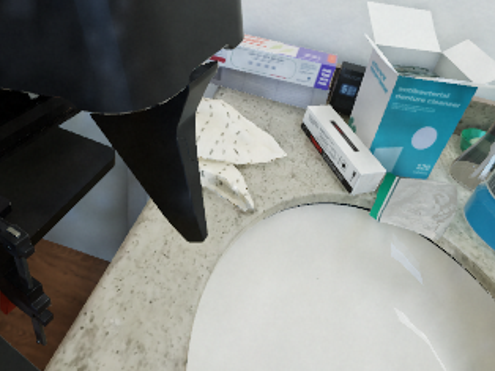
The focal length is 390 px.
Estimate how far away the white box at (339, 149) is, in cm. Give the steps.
Physical span ≈ 16.2 cm
Edges: (306, 110), (375, 190)
Span in pixels = √((375 − 306)² + (190 − 110)²) = 106 px
Distance from the camera = focal length × physical span ÷ span in pixels = 390 × 16.2 ÷ 106 = 59.6 cm
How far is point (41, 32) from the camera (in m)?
0.063
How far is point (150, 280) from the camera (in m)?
0.389
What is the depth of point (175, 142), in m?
0.159
